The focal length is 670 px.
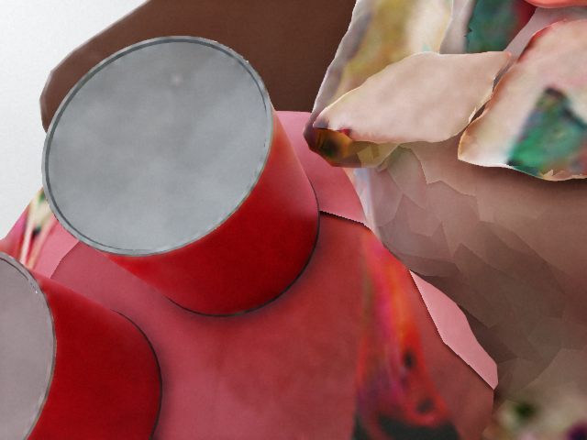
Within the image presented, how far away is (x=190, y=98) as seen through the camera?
187 millimetres

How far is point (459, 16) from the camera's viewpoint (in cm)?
20.4

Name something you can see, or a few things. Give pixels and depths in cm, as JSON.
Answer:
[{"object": "red tin can", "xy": [118, 146], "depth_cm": 18.6}]

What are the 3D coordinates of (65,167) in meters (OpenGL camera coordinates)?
(-0.064, 0.015, -0.188)

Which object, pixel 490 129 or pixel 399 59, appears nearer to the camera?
pixel 490 129

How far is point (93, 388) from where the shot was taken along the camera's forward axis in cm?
18.4

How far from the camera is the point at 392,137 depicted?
0.565 feet

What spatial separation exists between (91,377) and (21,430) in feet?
0.082

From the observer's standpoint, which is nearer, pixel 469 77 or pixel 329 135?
pixel 469 77

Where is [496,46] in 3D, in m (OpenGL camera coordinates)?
(0.059, 0.050, -0.193)

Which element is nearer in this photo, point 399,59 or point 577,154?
point 577,154

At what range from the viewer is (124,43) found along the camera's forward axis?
1.012ft

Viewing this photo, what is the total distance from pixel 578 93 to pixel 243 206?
0.280 feet

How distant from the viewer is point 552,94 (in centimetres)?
16.0

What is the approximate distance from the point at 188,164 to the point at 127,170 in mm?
18

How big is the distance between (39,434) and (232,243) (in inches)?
2.66

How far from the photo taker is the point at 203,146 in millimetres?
180

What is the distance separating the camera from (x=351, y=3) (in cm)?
28.8
